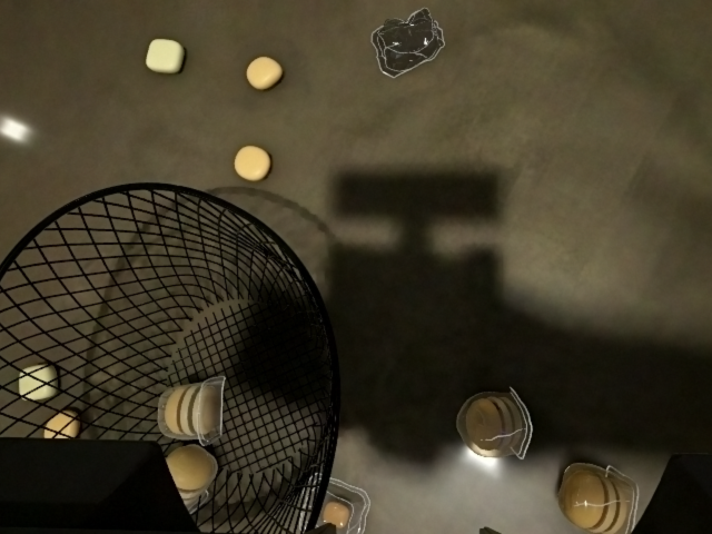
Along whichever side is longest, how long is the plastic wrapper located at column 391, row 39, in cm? Roughly 4.6 centimeters.
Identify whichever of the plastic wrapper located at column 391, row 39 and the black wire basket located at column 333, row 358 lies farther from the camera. That would be the plastic wrapper.
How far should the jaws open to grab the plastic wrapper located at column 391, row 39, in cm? 3.1 centimeters or so.
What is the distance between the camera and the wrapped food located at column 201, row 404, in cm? Maybe 26.6 centimeters.
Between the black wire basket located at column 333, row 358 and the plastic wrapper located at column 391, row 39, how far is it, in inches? I'd say 8.6 inches.
